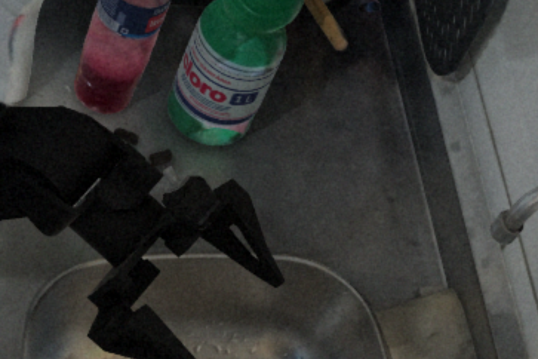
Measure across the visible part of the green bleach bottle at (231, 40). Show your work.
Actual size ≈ 8.8 cm
Endpoints: (196, 23), (279, 63)
Size in pixels = √((279 − 196)² + (63 − 23)²) = 92 px
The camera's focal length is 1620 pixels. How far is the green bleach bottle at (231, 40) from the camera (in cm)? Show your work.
Depth = focal length × actual size / size in pixels = 1620 × 8.8 / 92 = 155.0 cm
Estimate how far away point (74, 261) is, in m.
1.545
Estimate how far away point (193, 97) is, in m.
1.609
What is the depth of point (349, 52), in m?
1.794
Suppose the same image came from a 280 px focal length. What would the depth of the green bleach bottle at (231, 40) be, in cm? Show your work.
Depth = focal length × actual size / size in pixels = 280 × 8.8 / 92 = 26.8 cm
